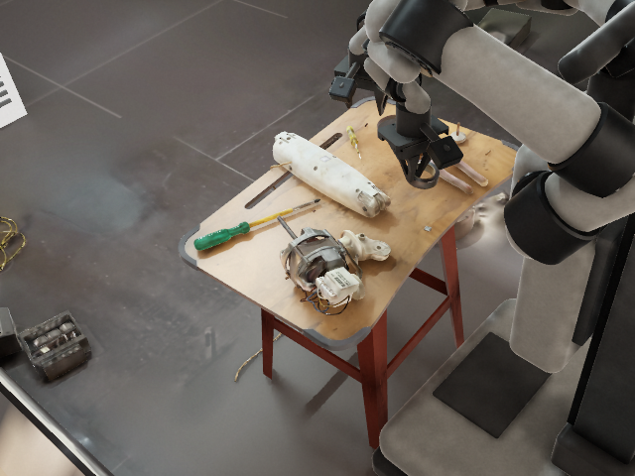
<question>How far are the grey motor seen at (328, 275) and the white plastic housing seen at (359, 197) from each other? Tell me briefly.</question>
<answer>Somewhere around 0.24 metres.</answer>
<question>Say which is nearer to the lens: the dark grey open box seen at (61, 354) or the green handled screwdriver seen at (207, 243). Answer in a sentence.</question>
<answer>The green handled screwdriver is closest.</answer>
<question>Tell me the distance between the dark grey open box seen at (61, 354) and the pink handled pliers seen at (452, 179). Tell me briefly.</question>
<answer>Approximately 1.03 metres.</answer>
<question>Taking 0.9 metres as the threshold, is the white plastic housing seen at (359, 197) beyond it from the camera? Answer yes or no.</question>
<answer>Yes</answer>
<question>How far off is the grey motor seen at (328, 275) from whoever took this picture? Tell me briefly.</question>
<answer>1.06 metres.</answer>
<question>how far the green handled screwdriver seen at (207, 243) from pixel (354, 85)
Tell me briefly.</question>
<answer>Just about 0.40 metres.</answer>
